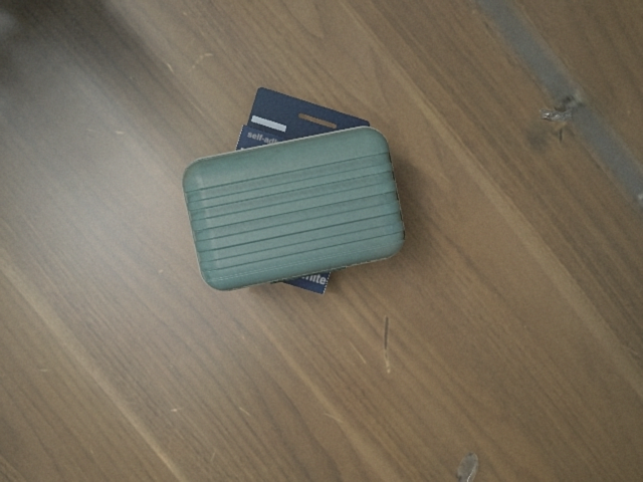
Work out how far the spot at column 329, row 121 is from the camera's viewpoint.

around 480 millimeters

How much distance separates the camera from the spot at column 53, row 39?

around 468 millimeters

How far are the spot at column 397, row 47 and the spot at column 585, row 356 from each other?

around 247 millimeters

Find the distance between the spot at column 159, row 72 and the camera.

around 474 millimeters

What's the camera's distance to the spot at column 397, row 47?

around 483 millimeters

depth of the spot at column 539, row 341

around 501 millimeters

